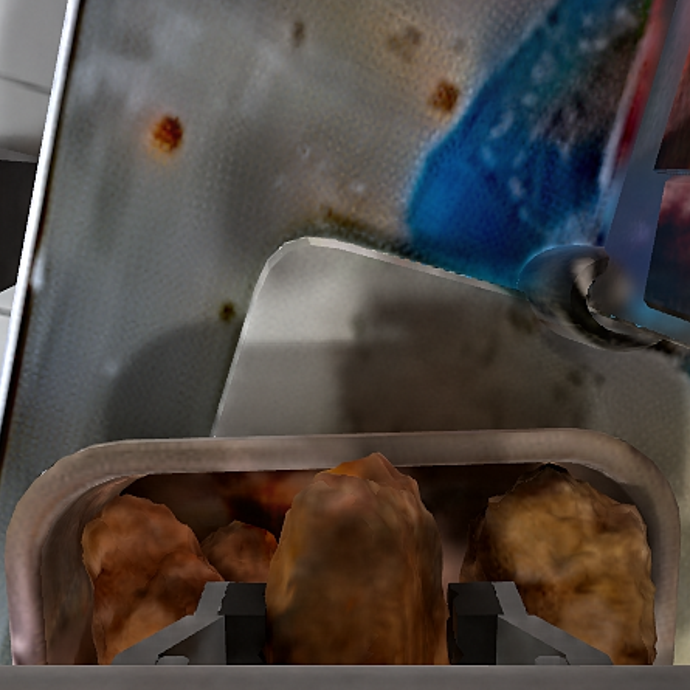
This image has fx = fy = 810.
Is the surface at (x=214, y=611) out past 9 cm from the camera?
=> yes
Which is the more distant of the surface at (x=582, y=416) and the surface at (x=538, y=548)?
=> surface at (x=582, y=416)
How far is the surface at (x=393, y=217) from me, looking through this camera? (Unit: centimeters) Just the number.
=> 27.6
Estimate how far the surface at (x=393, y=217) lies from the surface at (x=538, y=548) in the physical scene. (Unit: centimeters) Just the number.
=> 11.7
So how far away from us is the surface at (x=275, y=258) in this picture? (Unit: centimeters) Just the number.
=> 26.3
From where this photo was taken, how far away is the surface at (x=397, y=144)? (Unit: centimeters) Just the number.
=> 27.2
